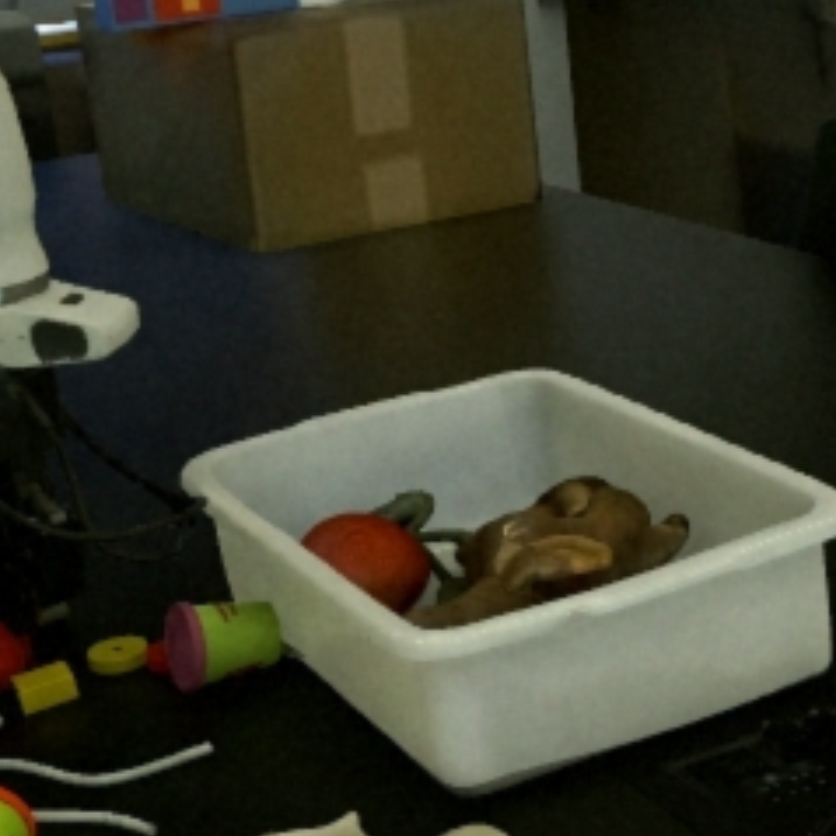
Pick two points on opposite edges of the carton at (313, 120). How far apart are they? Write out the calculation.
Real size ≈ 26.7 cm
Edge pixels: (299, 7), (328, 241)
Size in pixels = √((328 - 299)² + (241 - 7)²) = 236 px
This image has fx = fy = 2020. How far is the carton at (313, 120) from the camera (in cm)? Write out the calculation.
Distance = focal length × real size / size in pixels = 2020 × 26.7 / 236 = 228.5 cm
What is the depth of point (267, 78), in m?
2.265
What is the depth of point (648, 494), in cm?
121.2
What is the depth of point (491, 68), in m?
2.391
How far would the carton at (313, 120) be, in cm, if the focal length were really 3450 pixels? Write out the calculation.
Distance = focal length × real size / size in pixels = 3450 × 26.7 / 236 = 390.3 cm
